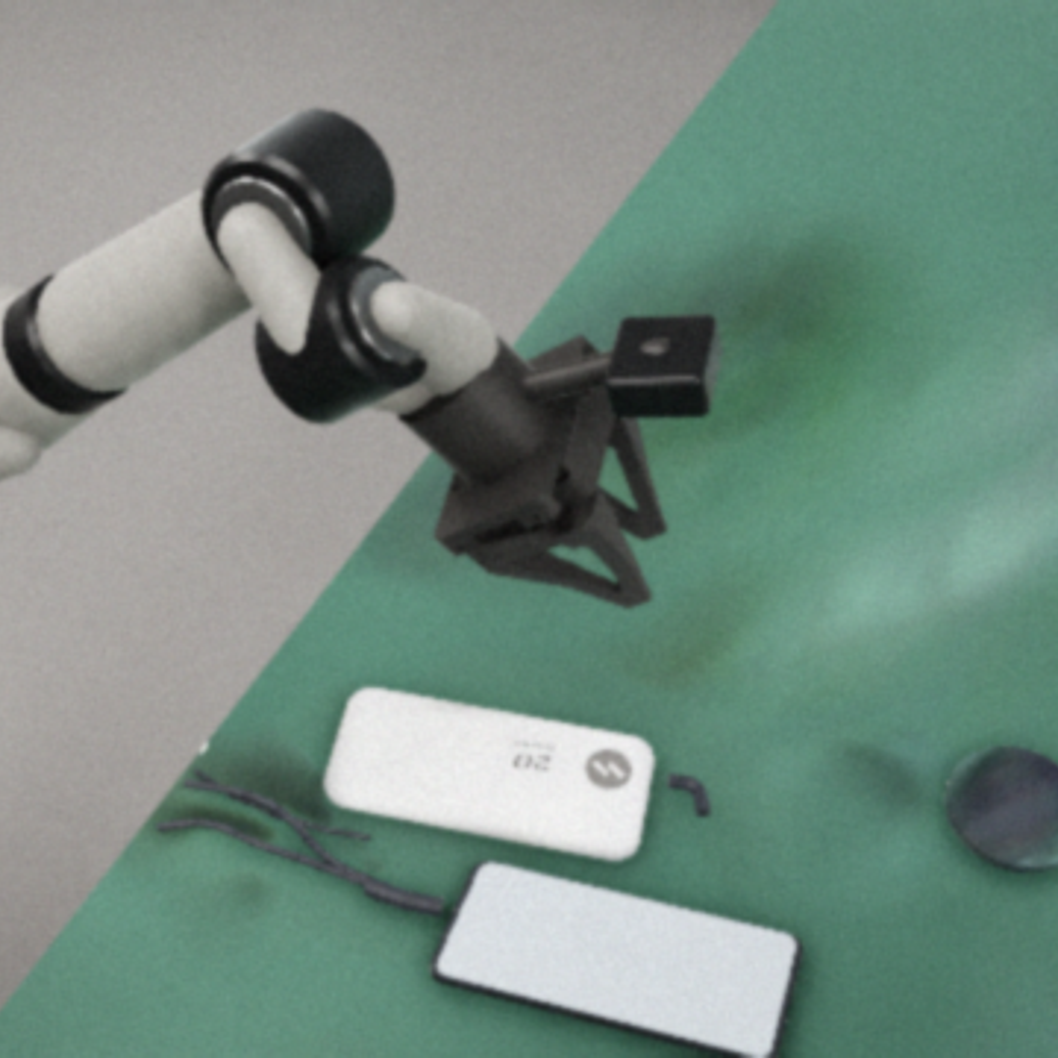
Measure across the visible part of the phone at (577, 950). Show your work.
Actual size ≈ 16.5 cm
Endpoints: (449, 919), (790, 1004)
Size in pixels = √((790 - 449)² + (1004 - 919)²) = 351 px
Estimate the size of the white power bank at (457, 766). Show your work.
Actual size ≈ 16.1 cm
Endpoints: (335, 743), (645, 802)
Size in pixels = √((645 - 335)² + (802 - 743)²) = 316 px
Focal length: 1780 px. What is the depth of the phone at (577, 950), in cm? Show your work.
Distance = focal length × actual size / size in pixels = 1780 × 16.5 / 351 = 83.7 cm
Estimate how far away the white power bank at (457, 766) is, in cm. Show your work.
Distance = focal length × actual size / size in pixels = 1780 × 16.1 / 316 = 90.7 cm
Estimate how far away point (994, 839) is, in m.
0.89
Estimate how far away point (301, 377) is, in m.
0.72
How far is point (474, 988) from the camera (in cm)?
84.3
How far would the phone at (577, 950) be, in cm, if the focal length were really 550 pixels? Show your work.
Distance = focal length × actual size / size in pixels = 550 × 16.5 / 351 = 25.9 cm
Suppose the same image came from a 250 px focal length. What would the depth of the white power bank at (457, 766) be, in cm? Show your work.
Distance = focal length × actual size / size in pixels = 250 × 16.1 / 316 = 12.7 cm
